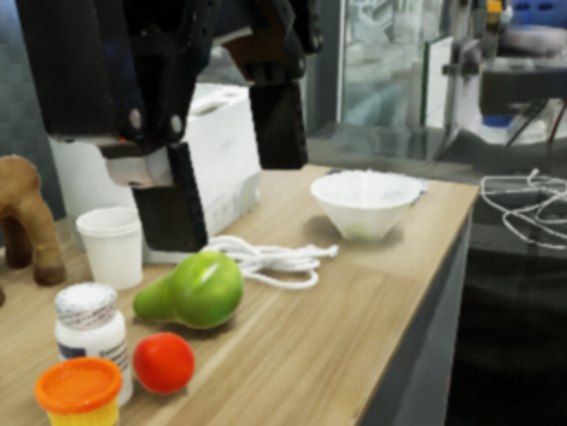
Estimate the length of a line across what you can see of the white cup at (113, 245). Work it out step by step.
Real size ≈ 8.4 cm
Edges: (104, 208), (125, 288)
Apparent size = √((125 - 104)² + (288 - 208)²) = 83 px
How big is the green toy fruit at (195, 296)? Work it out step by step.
Real size ≈ 8.3 cm
Edges: (162, 322), (237, 265)
Apparent size = √((237 - 162)² + (322 - 265)²) = 94 px
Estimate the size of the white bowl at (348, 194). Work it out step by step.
Real size ≈ 9.2 cm
Edges: (321, 206), (407, 206)
Apparent size = 407 - 321 = 86 px
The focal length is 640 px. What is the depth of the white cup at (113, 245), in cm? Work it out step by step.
Depth = focal length × real size / apparent size = 640 × 8.4 / 83 = 64.8 cm
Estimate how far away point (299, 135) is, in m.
0.276
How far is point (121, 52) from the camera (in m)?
0.165
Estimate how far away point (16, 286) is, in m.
0.620
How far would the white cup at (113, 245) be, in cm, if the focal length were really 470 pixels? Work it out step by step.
Depth = focal length × real size / apparent size = 470 × 8.4 / 83 = 47.6 cm
